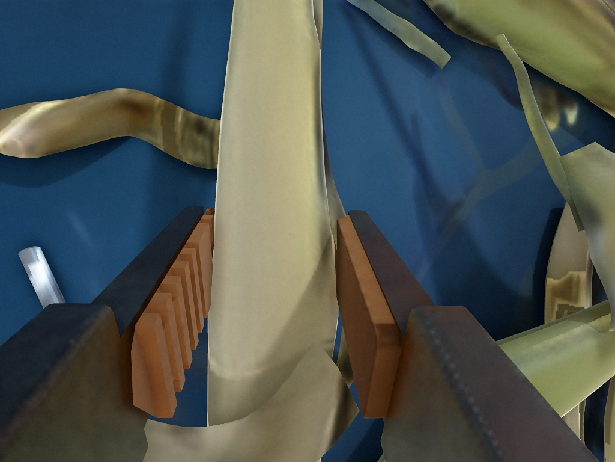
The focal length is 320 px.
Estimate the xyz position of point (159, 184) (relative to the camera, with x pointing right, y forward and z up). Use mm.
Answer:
(-59, 129, 19)

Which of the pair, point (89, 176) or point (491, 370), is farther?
point (89, 176)

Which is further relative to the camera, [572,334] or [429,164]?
[429,164]

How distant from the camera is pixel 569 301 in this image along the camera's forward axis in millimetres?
132

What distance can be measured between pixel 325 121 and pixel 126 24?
0.291ft

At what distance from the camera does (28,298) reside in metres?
0.12

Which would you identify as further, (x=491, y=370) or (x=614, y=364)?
(x=614, y=364)

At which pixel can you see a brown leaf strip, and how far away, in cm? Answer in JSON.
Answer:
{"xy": [56, 119], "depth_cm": 11.4}

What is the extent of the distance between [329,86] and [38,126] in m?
0.11

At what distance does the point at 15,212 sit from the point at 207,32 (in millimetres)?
103

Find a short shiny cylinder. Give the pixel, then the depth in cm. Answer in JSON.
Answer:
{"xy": [53, 293], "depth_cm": 12.1}

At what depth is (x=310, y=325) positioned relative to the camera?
6.3 cm

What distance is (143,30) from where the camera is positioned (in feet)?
0.43

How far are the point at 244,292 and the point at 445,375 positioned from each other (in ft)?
0.14

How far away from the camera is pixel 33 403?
0.92 inches

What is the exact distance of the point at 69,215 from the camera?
12.6 centimetres

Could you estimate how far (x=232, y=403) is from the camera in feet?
0.20

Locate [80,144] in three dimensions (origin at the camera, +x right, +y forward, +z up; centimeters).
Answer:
(-8.1, 11.6, 3.1)

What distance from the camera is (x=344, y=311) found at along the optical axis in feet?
0.19
